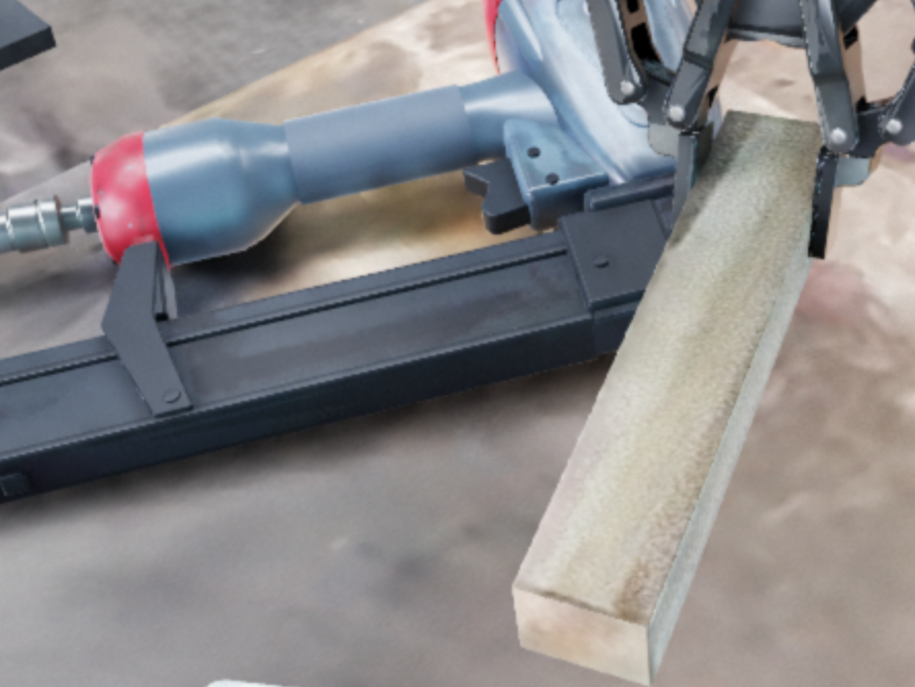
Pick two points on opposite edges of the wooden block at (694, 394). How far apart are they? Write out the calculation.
Physical span ≈ 4.8 cm
Endpoints: (613, 363), (754, 417)
Apparent span = √((754 - 613)² + (417 - 363)²) = 151 px
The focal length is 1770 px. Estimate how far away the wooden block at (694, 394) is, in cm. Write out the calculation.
Depth = focal length × physical span / apparent span = 1770 × 4.8 / 151 = 56.3 cm
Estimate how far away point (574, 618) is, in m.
0.481
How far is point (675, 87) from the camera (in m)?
0.599
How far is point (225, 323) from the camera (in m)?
0.697
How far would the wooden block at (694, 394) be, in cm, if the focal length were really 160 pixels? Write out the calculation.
Depth = focal length × physical span / apparent span = 160 × 4.8 / 151 = 5.1 cm
